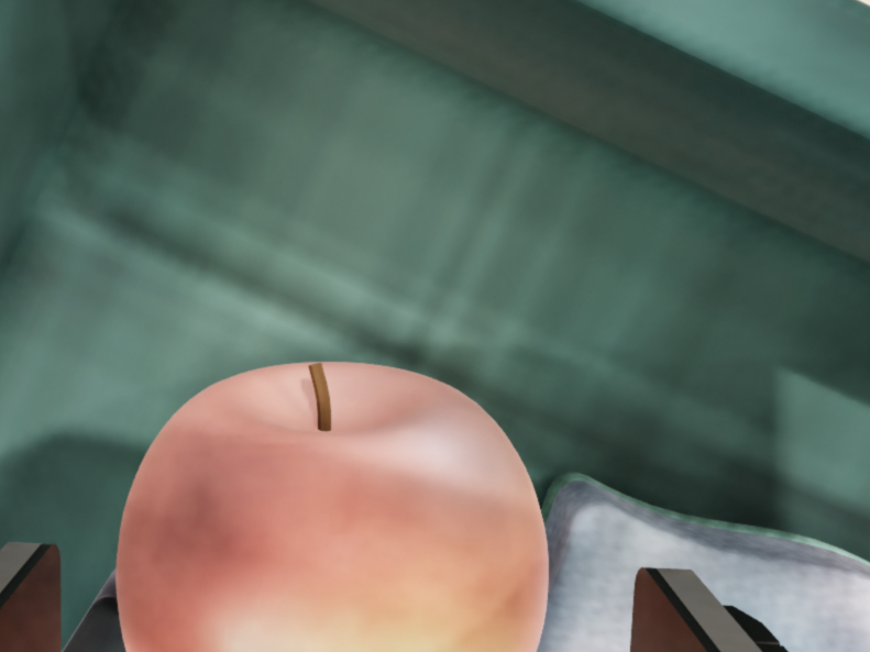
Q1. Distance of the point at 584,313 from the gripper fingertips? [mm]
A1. 85 mm

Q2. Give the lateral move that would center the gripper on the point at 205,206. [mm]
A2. 29 mm to the left

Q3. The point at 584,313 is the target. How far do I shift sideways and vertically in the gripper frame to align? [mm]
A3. 50 mm to the right, 36 mm up

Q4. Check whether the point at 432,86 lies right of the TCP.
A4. yes

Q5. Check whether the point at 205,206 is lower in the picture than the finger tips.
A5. no

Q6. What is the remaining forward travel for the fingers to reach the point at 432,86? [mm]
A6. 57 mm

